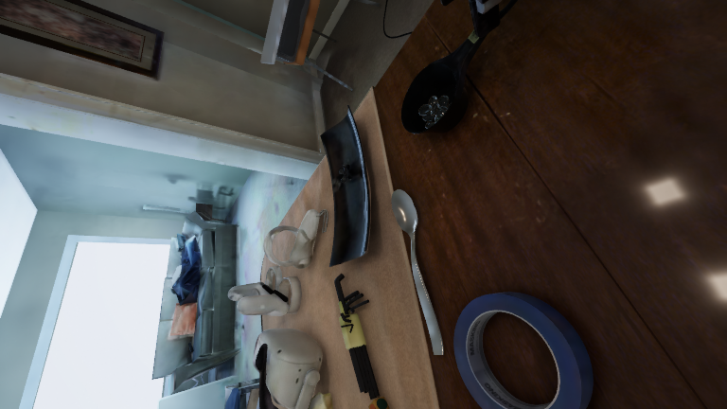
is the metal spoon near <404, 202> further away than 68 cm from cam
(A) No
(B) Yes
(A) No

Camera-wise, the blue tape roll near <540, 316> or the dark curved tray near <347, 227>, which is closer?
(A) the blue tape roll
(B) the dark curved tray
(A) the blue tape roll

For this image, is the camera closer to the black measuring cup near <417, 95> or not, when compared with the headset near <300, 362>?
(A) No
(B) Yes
(B) Yes

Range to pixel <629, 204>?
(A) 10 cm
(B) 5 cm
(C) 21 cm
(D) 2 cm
(C) 21 cm

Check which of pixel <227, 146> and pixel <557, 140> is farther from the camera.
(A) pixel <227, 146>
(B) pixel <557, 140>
(A) pixel <227, 146>

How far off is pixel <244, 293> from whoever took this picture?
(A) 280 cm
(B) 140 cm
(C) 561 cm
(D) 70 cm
(D) 70 cm

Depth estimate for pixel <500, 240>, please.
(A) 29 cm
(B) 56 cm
(A) 29 cm

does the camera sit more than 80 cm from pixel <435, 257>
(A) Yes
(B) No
(B) No

